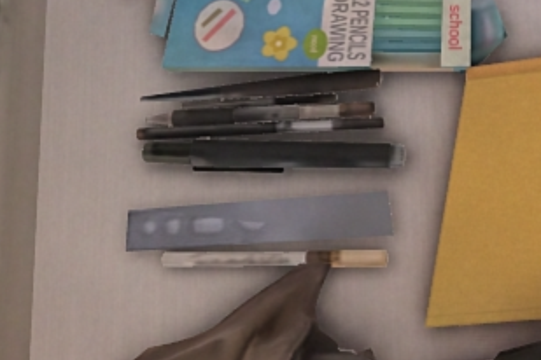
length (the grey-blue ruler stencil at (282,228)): 0.157 metres
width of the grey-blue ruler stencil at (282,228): 0.024 metres
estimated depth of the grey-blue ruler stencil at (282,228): 0.435 metres
